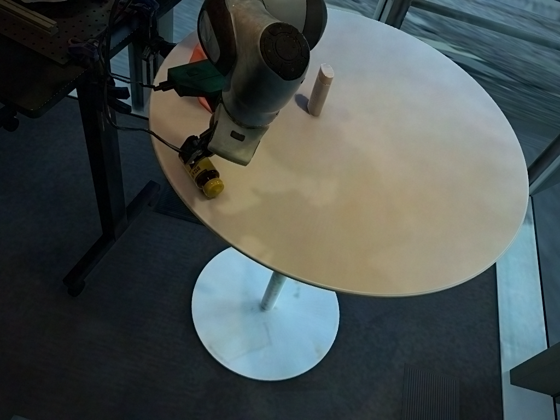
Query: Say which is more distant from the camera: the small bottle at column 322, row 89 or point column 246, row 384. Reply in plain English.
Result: I think point column 246, row 384.
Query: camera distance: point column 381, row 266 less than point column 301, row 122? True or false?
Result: True.
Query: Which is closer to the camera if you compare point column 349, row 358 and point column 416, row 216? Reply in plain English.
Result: Pretty sure it's point column 416, row 216.
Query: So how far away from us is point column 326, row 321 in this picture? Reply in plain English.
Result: Close to 204.1 centimeters.
